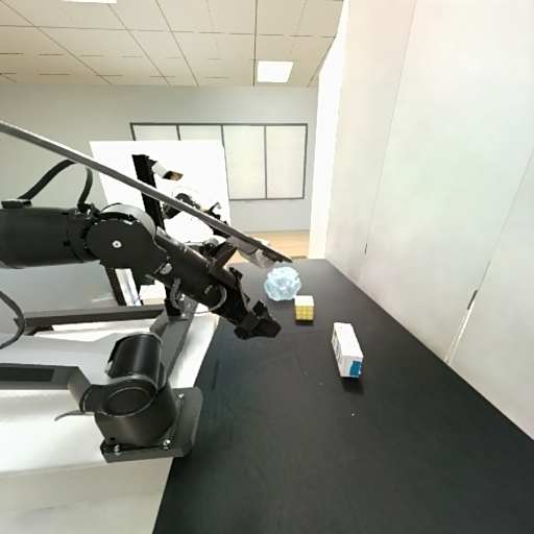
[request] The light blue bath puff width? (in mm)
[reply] 142
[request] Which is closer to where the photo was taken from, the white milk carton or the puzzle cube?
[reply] white milk carton
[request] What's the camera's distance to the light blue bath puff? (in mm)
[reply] 702
